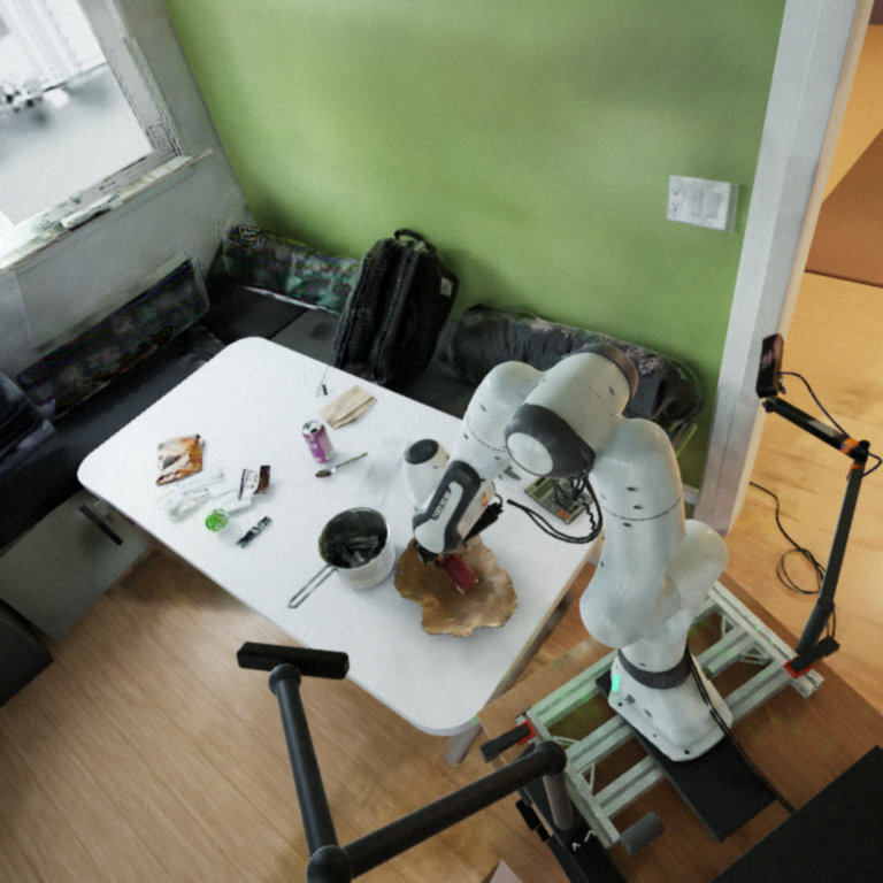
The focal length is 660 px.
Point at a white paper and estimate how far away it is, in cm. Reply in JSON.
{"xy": [385, 461], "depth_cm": 185.2}
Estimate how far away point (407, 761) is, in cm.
200.1
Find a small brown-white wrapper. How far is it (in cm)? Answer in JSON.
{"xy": [262, 477], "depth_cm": 186.7}
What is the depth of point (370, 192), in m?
2.429
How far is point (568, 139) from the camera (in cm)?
177.3
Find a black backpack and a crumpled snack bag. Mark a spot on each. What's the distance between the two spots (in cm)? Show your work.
Black backpack: at (392, 298), depth ≈ 222.3 cm
Crumpled snack bag: at (171, 460), depth ≈ 197.9 cm
Difference in the image plane ≈ 84.1 cm
Depth difference = 222.3 - 197.9 = 24.4 cm
Straight-line distance = √(difference in the image plane² + depth difference²) = √(84.1² + 24.4²) = 87.6 cm
